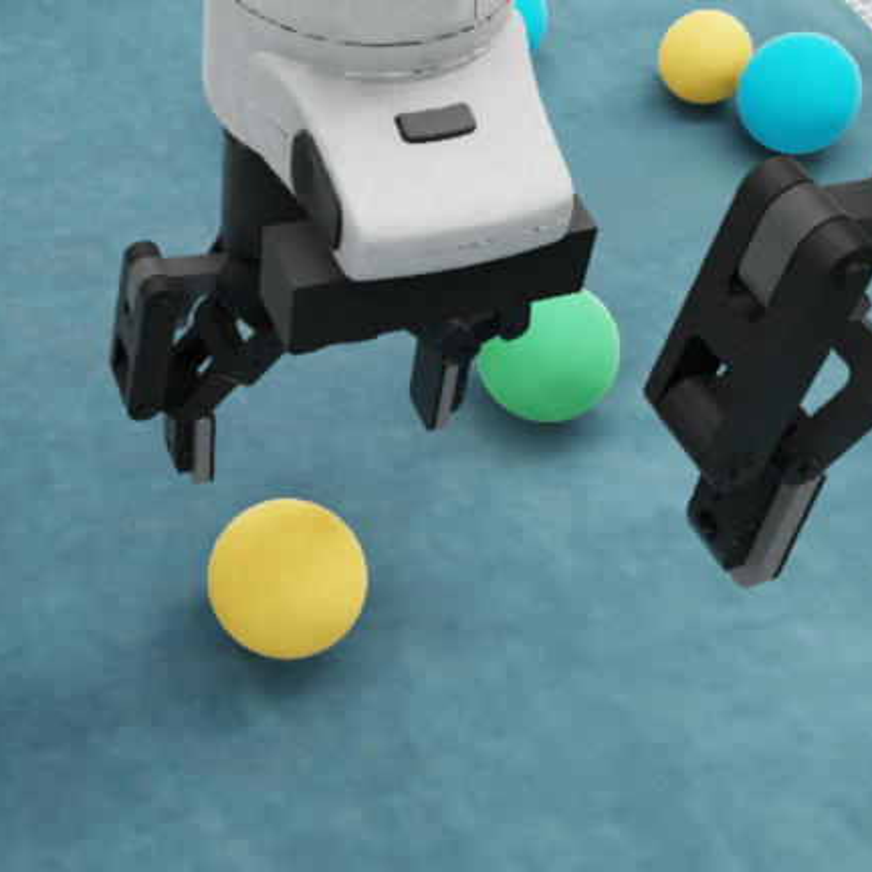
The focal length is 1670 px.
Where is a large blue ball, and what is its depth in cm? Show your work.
Location: (820, 83)
Edges: (736, 92), (861, 92)
Apparent size = 861 - 736 = 125 px
Real size ~ 6.2 cm
Depth = focal length * real size / apparent size = 1670 * 6.2 / 125 = 82.8 cm
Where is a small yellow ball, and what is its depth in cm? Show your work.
Location: (719, 47)
Edges: (683, 98), (724, 12)
Apparent size = sqrt((724 - 683)**2 + (98 - 12)**2) = 95 px
Real size ~ 4.9 cm
Depth = focal length * real size / apparent size = 1670 * 4.9 / 95 = 86.1 cm
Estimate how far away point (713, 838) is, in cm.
62.3
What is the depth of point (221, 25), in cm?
45.8
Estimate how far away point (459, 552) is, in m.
0.705
